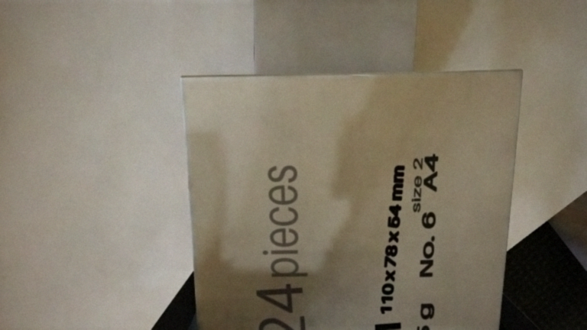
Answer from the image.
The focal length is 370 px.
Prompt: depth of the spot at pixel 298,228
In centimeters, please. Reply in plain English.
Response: Seen from the camera, the spot at pixel 298,228 lies at a depth of 8.9 cm.

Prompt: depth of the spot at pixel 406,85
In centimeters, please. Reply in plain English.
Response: Seen from the camera, the spot at pixel 406,85 lies at a depth of 8.3 cm.

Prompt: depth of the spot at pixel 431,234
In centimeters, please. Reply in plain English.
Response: Seen from the camera, the spot at pixel 431,234 lies at a depth of 8.9 cm.

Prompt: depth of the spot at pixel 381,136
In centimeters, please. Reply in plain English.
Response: Seen from the camera, the spot at pixel 381,136 lies at a depth of 8.5 cm.

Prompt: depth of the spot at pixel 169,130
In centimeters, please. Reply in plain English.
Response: Seen from the camera, the spot at pixel 169,130 lies at a depth of 28.1 cm.

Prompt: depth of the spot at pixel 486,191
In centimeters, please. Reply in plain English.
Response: Seen from the camera, the spot at pixel 486,191 lies at a depth of 8.7 cm.

